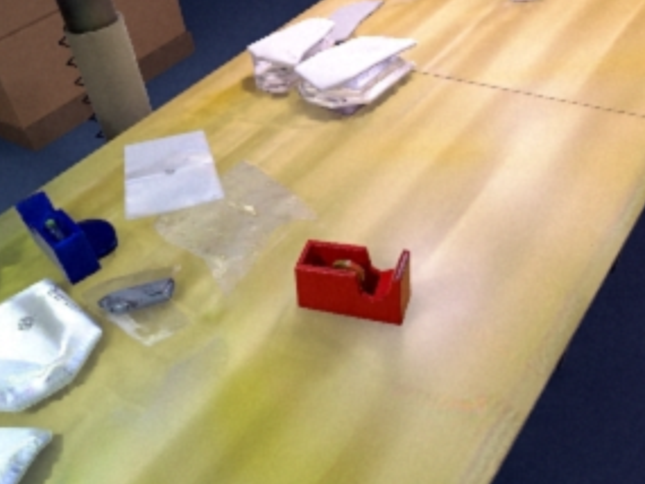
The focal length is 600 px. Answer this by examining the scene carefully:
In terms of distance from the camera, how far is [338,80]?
1468 millimetres

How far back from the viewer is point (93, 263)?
1.147 metres

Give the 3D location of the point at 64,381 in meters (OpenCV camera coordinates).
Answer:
(-0.415, 0.225, 0.928)

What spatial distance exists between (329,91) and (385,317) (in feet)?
2.341

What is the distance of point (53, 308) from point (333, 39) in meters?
1.159

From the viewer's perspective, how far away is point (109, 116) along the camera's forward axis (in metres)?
1.672

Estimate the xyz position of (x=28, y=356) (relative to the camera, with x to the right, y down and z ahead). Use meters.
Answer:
(-0.482, 0.188, 0.944)

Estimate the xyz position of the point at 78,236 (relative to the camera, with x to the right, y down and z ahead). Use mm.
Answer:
(-458, -8, 1102)

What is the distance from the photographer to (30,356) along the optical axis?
944 millimetres

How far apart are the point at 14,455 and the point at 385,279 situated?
618 millimetres

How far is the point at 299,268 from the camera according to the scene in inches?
38.48

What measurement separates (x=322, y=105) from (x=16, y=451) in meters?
1.037

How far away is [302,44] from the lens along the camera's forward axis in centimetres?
162.6

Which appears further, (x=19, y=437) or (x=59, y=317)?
(x=59, y=317)

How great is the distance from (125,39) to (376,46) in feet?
2.147

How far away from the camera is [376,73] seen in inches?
59.50

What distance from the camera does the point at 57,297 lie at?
1.061m

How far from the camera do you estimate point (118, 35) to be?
1.569 meters

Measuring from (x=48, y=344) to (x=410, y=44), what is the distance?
3.677 ft
